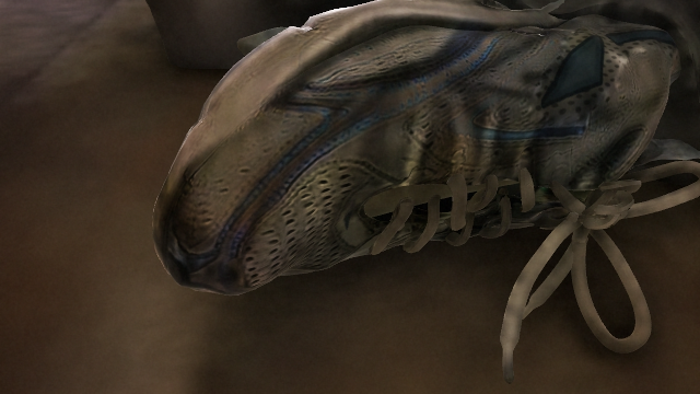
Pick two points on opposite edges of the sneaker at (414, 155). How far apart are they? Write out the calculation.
True size: about 15.6 cm
Edges: (210, 95), (624, 217)
Apparent size = sqrt((624 - 210)^2 + (217 - 95)^2) = 432 px
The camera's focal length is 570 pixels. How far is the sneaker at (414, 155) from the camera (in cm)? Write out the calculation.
Depth = focal length * true size / apparent size = 570 * 15.6 / 432 = 20.6 cm
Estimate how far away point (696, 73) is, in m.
0.256
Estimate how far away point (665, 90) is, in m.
0.231
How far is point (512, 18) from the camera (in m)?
0.234
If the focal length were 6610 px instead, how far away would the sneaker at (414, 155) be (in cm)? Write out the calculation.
Depth = focal length * true size / apparent size = 6610 * 15.6 / 432 = 238.7 cm
